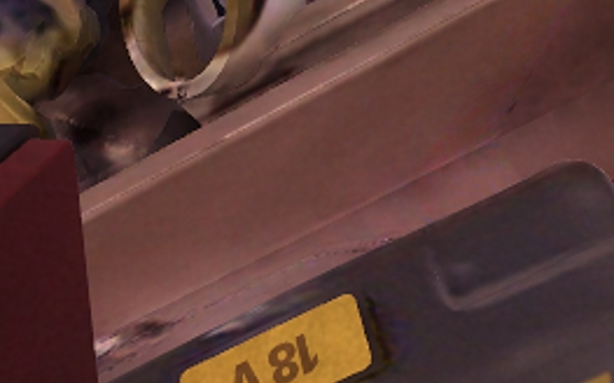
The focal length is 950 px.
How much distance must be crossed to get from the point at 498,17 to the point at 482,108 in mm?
65

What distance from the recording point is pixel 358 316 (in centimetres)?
38.8

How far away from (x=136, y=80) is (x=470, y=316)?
0.369 m

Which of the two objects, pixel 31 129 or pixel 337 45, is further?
pixel 337 45

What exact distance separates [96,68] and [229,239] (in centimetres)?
21.6

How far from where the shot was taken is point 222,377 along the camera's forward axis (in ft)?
1.331

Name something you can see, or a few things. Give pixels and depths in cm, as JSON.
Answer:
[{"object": "tape roll", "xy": [248, 22], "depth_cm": 44.7}]

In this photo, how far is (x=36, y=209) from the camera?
0.221ft

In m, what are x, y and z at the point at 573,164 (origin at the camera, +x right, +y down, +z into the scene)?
(0.107, -0.011, 0.377)

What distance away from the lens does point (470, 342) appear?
0.361 m

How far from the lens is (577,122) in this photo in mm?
501

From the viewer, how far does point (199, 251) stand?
54.0 centimetres

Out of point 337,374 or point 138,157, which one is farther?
point 138,157

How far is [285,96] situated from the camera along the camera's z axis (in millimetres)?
461

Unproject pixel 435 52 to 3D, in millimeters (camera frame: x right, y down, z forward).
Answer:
(62, -67, 453)

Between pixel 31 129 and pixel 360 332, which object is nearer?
pixel 31 129

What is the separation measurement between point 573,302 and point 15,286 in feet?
1.017

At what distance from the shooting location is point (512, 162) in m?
0.509
